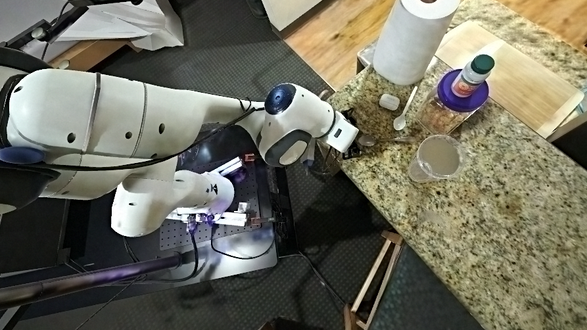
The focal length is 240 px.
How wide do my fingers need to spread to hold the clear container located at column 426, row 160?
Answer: roughly 12.0 centimetres
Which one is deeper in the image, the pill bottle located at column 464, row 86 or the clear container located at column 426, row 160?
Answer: the clear container
